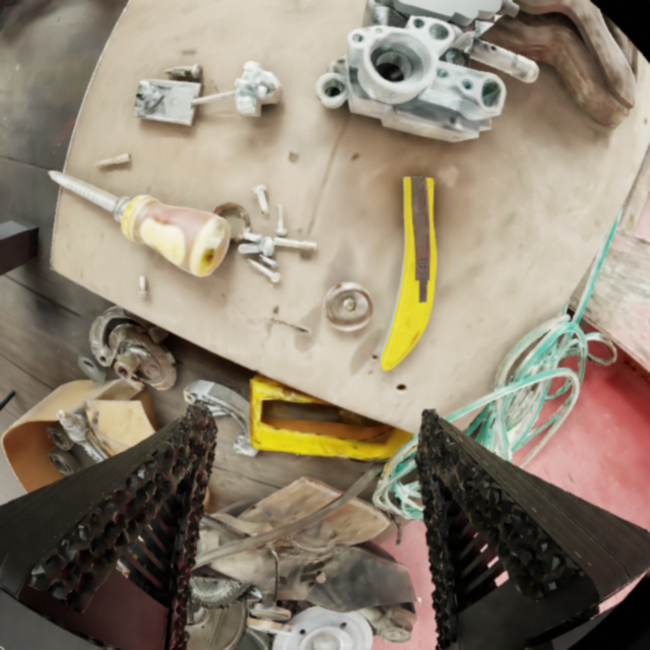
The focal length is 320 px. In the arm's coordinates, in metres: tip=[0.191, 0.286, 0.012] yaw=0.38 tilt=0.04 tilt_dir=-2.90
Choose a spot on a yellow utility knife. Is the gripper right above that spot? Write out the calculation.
Yellow utility knife: pixel (415, 220)
Where the gripper would land: (325, 313)
Error right in the image: about 0.043 m
Error up in the image: about 0.054 m
Image right, in the arm's axes = (cos(yaw), sin(yaw)) = (cos(0.38), sin(0.38)) = (0.929, 0.371)
Image up, in the arm's axes = (-sin(yaw), cos(yaw)) = (-0.371, 0.929)
Move = error right * image right + error up * image up = 0.043 * (0.929, 0.371) + 0.054 * (-0.371, 0.929) = (0.020, 0.066) m
New position = tip + move = (0.191, 0.286) + (0.020, 0.066) = (0.211, 0.352) m
Length of the move = sqrt(0.020^2 + 0.066^2) = 0.069 m
Lined up (within 0.02 m)? 0.069 >= 0.02, so no
